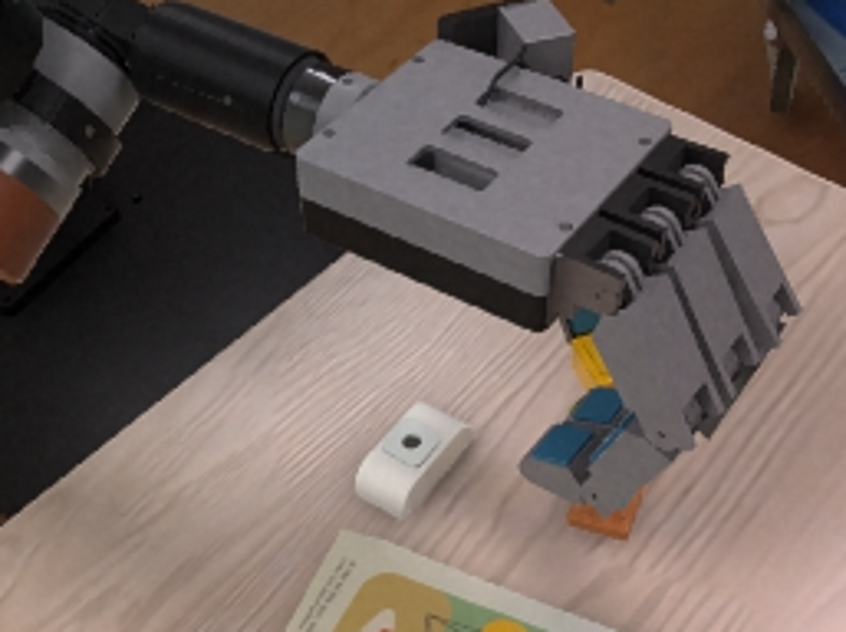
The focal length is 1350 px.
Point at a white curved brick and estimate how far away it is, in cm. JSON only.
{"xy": [413, 465], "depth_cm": 69.8}
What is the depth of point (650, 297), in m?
0.480
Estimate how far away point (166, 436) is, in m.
0.755
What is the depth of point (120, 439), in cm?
75.6
